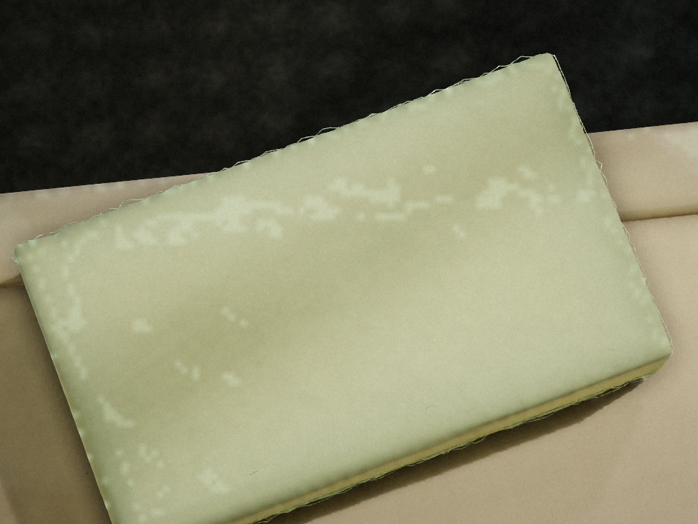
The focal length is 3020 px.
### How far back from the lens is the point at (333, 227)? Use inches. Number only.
23.5

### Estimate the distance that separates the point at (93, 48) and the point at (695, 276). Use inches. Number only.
30.5

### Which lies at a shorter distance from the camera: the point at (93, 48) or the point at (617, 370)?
point at (617, 370)

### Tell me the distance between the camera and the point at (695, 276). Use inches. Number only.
24.5

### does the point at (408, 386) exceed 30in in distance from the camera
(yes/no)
no

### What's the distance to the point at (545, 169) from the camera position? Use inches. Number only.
23.6

